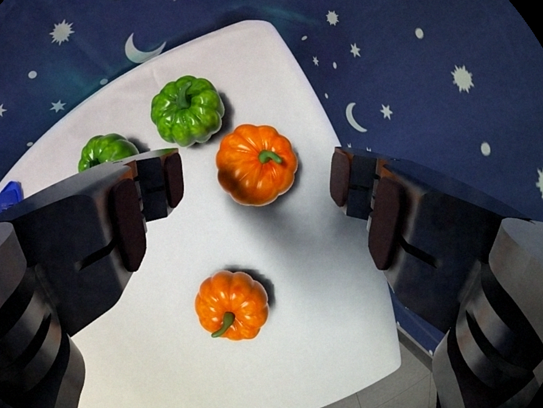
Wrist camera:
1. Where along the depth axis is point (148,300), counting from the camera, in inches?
That's 9.8 inches.
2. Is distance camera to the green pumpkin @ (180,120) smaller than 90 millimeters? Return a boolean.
false
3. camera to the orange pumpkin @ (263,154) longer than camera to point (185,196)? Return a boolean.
false
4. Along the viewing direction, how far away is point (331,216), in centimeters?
Maybe 26.8 centimeters.
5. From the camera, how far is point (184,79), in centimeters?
20.2 centimeters from the camera.
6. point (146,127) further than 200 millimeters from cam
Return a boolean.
true
